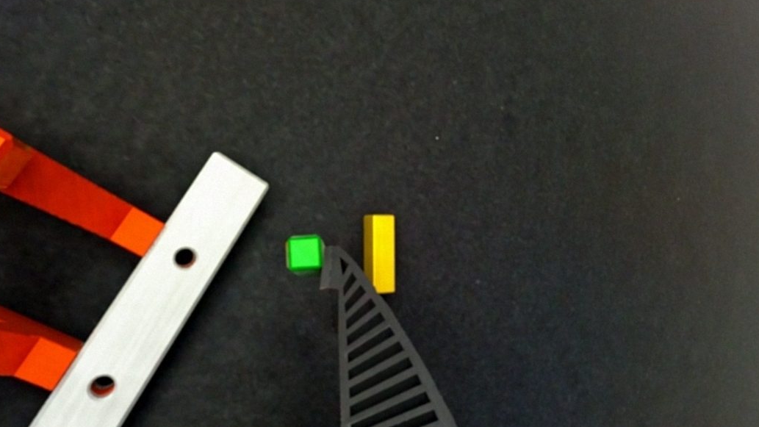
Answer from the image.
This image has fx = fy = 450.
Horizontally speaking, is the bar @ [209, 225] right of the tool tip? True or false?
False.
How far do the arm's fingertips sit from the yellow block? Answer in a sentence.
The gap between the jaw tips and the yellow block is about 4.2 cm.
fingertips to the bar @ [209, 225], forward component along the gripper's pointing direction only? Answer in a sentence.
Only counting the approach direction, the bar @ [209, 225] is forward of the fingertip plane by 1.8 cm.
